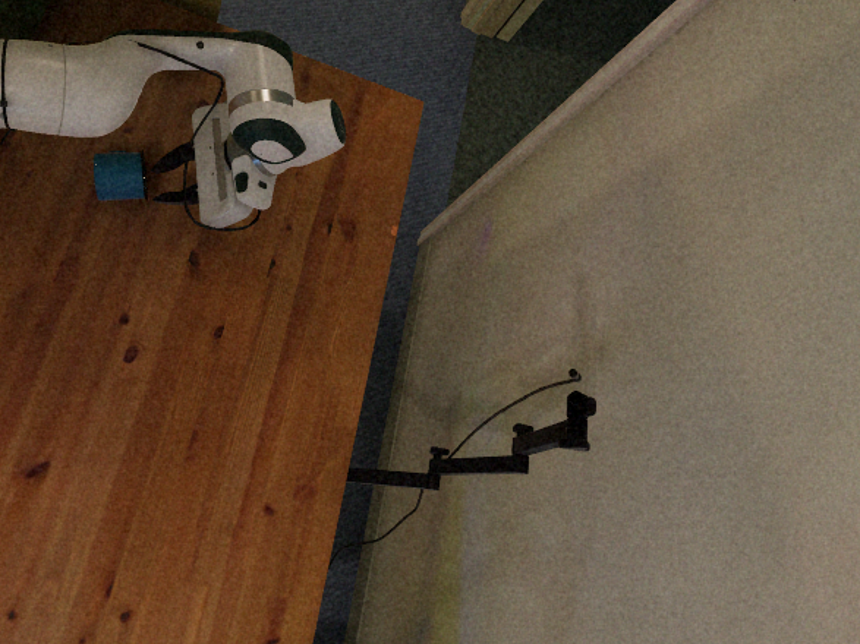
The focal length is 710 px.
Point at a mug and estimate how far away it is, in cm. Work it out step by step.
Pixel: (125, 166)
Edge pixels: (120, 150), (120, 200)
Size in the image = 200 - 150 = 50 px
Actual size: about 8.3 cm
Distance from the camera = focal length * actual size / size in the image = 710 * 8.3 / 50 = 117.9 cm
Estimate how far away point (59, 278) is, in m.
1.17
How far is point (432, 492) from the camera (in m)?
1.61
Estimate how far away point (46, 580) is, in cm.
103.4
